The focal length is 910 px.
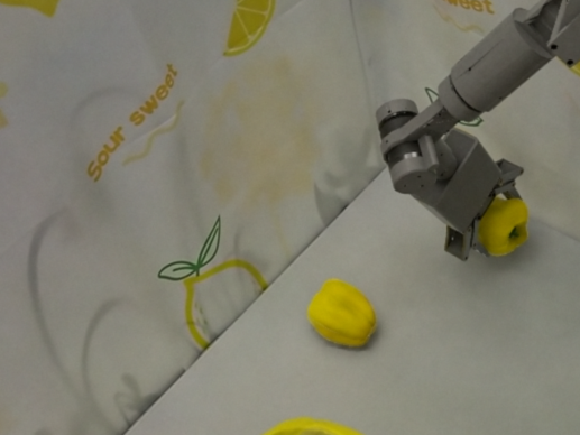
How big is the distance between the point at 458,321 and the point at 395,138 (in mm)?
376

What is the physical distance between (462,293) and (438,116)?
40.9cm

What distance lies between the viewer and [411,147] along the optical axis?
0.928 metres

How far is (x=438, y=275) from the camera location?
4.153 feet

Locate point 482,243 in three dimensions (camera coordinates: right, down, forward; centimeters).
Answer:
(25.9, 3.5, 120.8)

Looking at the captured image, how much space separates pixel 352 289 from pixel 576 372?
30.6cm

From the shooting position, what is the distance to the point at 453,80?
864 mm

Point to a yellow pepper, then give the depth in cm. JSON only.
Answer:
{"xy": [337, 299], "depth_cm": 118.7}

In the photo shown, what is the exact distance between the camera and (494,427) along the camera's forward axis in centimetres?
110.5

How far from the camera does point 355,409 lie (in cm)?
115.9

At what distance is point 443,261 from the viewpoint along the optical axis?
1.279 meters

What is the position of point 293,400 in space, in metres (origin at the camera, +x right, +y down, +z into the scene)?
(0.005, 0.239, 1.185)

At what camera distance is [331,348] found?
1225 mm

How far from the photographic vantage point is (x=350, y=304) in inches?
46.85
